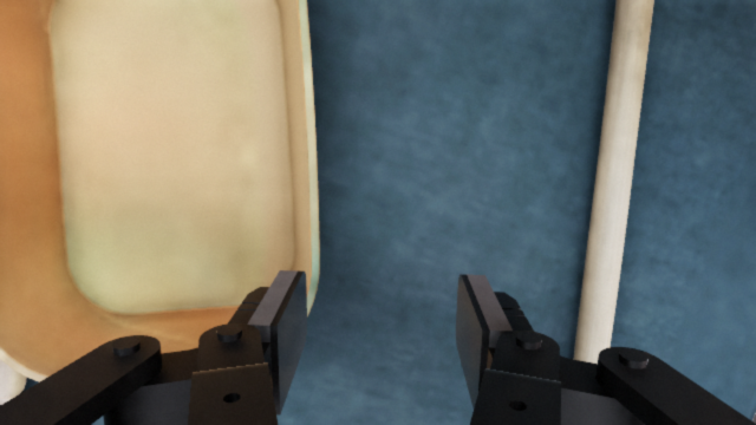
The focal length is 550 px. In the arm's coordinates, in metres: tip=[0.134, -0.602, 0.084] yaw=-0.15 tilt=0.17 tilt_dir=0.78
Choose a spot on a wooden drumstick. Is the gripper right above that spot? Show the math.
Wooden drumstick: pixel (627, 80)
Spot straight below the gripper: (363, 248)
Offset right in the picture ≈ 0.110 m
Offset up in the picture ≈ 0.075 m
Picture right, in the arm's axes = (cos(yaw), sin(yaw)) = (cos(-0.15), sin(-0.15)) = (0.989, -0.149)
Picture up, in the arm's axes = (-sin(yaw), cos(yaw)) = (0.149, 0.989)
Move = offset right * picture right + offset up * picture up = 0.110 * (0.989, -0.149) + 0.075 * (0.149, 0.989) = (0.120, 0.058) m
Target = tip + move = (0.134, -0.602) + (0.120, 0.058) = (0.254, -0.544) m
Length of the move = sqrt(0.120^2 + 0.058^2) = 0.133 m
Lined up (within 0.02 m)? 0.133 >= 0.02, so no
